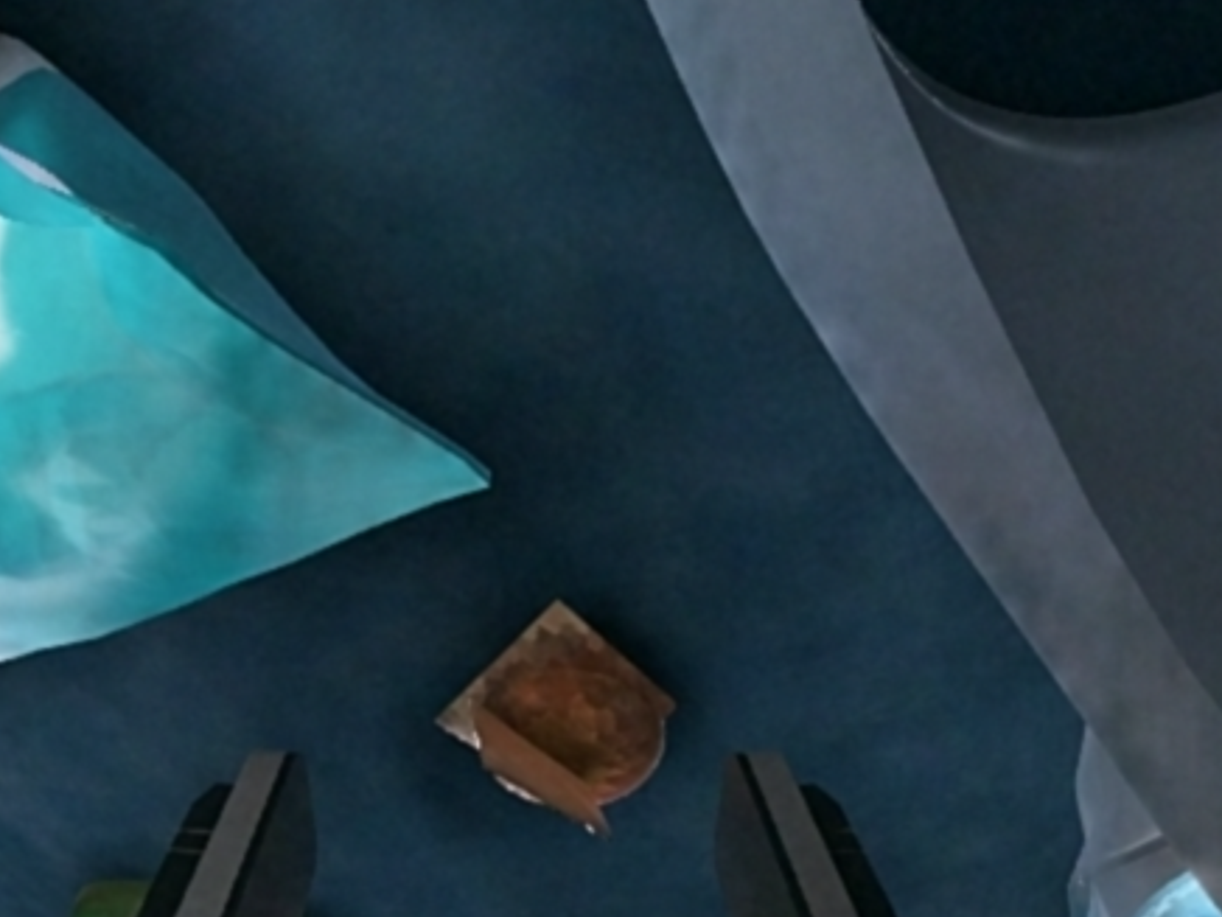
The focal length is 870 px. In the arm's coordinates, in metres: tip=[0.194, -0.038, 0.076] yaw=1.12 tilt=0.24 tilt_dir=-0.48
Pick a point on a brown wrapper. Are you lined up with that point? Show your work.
Brown wrapper: pixel (584, 733)
Where the gripper would land: (516, 757)
Offset right in the image ≈ 0.010 m
Offset up in the image ≈ 0.006 m
Image right, in the arm's axes = (cos(yaw), sin(yaw)) = (cos(1.12), sin(1.12)) = (0.436, 0.900)
Image up, in the arm's axes = (-sin(yaw), cos(yaw)) = (-0.900, 0.436)
Move = offset right × image right + offset up × image up = 0.010 × (0.436, 0.900) + 0.006 × (-0.900, 0.436) = (-0.001, 0.012) m
Target = tip + move = (0.194, -0.038) + (-0.001, 0.012) = (0.193, -0.026) m
Distance to move = √((-0.001)² + 0.012²) = 0.012 m
Lined up (within 0.02 m)? 0.012 < 0.02, so yes
